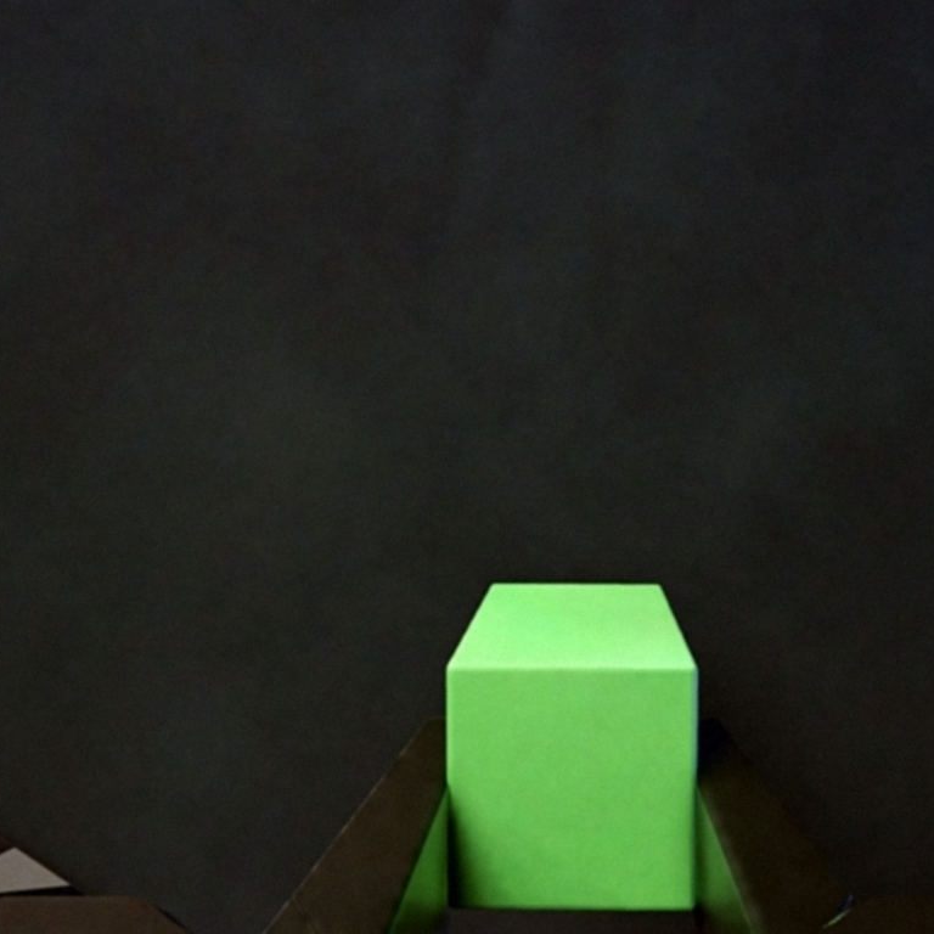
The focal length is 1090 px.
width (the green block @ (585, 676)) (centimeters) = 2.8
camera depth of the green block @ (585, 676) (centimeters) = 12.3
